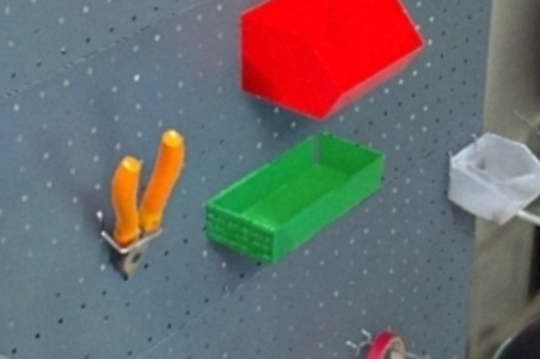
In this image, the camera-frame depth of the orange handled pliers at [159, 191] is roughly 1.23 m.
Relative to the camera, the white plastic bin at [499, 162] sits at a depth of 1.78 m.
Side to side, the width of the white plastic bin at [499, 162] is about 0.10 m.
